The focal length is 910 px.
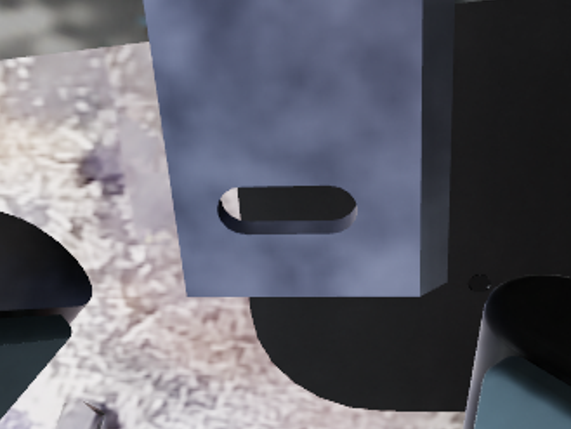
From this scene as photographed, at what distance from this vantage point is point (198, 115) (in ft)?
0.332

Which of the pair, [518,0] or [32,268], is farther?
[518,0]

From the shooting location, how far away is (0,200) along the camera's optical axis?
1005mm

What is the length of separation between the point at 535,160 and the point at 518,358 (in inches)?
16.49

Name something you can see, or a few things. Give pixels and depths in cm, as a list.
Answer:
- slotted metal plate (341,108): 9.9 cm

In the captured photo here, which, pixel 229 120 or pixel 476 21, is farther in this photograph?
pixel 476 21

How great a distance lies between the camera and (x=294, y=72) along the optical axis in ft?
0.320

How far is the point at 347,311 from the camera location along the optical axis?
0.552 m

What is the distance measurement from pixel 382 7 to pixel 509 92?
394 millimetres

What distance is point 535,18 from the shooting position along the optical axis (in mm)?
449

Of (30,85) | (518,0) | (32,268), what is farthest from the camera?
(30,85)

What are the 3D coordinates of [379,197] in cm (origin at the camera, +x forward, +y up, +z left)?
(10.5, 0.2, -1.1)

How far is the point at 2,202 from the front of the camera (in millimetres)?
1006

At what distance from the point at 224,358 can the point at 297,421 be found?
0.129m

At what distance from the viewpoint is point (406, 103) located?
98 mm

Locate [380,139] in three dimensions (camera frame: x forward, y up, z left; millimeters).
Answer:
(101, 8, -11)

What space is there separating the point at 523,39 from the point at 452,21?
0.379 meters

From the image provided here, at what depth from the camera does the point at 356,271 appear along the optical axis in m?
0.110
